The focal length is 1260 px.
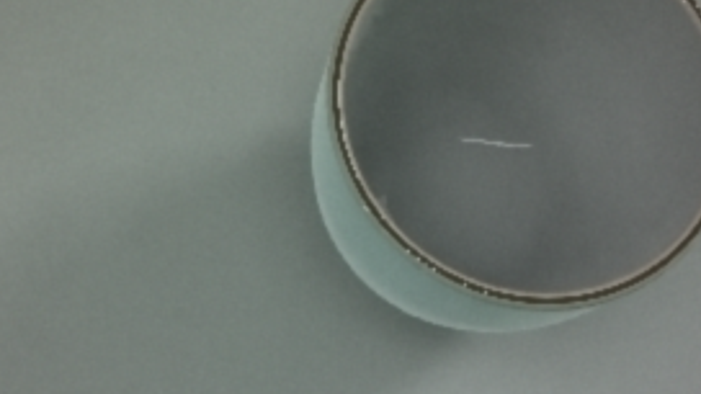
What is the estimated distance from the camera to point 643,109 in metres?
0.256

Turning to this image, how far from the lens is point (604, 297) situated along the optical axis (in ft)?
0.701

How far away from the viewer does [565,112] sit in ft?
0.915

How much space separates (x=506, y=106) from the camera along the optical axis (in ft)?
0.942

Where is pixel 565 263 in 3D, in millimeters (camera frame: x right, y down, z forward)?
(46, 14, 270)

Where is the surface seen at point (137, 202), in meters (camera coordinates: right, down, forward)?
(-0.048, 0.001, 0.282)

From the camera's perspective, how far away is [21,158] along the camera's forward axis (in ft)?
0.923

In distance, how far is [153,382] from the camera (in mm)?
273

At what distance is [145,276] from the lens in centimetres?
27.9

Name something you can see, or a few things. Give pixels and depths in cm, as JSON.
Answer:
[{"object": "light blue cup", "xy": [591, 75], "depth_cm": 26.7}]

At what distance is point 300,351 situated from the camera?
279mm

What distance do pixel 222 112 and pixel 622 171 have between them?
0.298 ft
